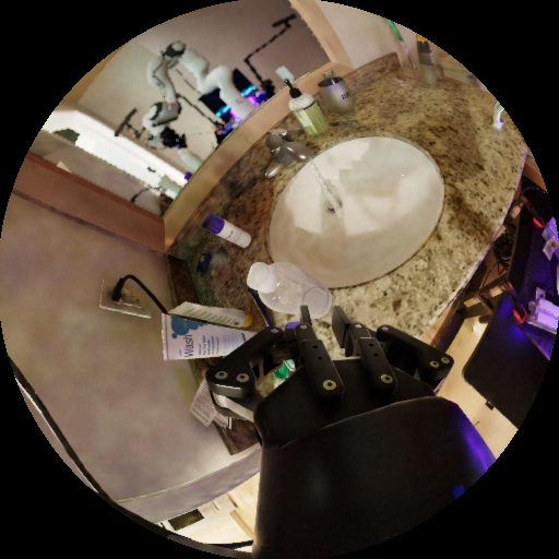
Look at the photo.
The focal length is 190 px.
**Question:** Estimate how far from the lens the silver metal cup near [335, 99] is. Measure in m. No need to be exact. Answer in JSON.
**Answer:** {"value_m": 0.35}

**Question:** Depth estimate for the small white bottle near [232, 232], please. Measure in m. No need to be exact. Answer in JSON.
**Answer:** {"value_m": 0.39}

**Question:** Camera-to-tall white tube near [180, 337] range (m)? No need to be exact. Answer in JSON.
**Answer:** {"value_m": 0.22}

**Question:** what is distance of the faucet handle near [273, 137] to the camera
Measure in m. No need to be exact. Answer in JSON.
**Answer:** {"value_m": 0.37}

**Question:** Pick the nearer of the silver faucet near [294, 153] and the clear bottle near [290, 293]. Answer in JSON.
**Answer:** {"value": "clear bottle"}

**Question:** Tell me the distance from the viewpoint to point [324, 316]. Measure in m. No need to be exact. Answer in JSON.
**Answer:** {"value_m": 0.31}

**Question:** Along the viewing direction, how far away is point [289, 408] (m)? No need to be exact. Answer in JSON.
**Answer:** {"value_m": 0.06}

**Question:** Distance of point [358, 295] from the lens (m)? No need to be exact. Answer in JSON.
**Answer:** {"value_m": 0.28}

